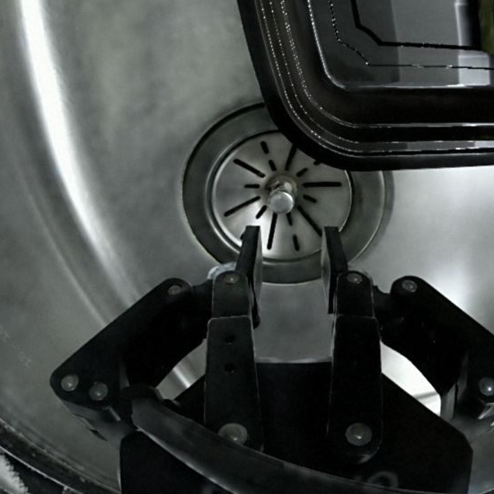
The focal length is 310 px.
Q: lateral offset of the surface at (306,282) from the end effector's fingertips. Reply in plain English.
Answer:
1.0cm to the right, more or less.
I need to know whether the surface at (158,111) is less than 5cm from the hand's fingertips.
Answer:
Nope
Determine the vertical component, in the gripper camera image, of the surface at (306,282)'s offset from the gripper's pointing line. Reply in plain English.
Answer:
About 5.0cm down.
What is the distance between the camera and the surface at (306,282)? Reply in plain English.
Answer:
I'd estimate 19.8cm.
